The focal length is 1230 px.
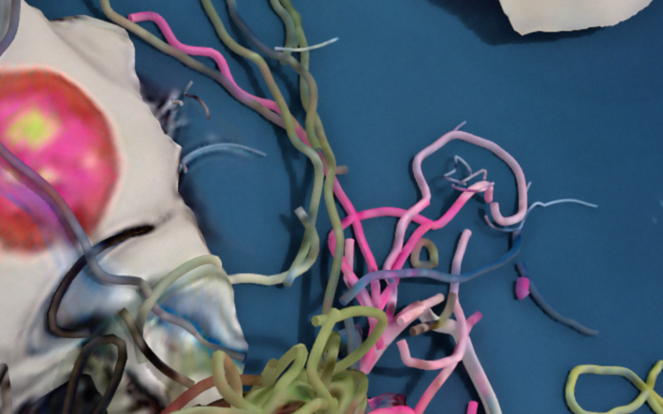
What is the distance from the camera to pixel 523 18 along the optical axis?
45.3cm

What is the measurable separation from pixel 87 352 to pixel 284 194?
92 mm

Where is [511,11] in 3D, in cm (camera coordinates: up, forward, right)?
(7.2, 45.0, 6.6)

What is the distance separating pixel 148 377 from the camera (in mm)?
347

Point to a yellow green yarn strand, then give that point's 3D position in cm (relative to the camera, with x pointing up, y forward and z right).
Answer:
(655, 401), at (-6.8, 42.4, 11.2)

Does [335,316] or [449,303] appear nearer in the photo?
[335,316]

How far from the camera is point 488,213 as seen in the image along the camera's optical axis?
1.411ft

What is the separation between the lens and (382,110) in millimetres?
428

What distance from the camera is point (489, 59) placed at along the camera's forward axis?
0.460 meters

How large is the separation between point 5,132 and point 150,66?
0.061m

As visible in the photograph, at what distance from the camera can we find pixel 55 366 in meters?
0.338

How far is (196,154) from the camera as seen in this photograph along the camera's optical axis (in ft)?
1.275

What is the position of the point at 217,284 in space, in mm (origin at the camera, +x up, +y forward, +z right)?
(-23, 365, -34)

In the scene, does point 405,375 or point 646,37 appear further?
point 646,37

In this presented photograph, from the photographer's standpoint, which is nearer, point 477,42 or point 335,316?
point 335,316

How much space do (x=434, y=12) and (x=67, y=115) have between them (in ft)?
0.517

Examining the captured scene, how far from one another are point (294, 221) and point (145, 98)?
0.201 feet

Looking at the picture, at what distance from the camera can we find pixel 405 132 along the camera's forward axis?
1.406 feet
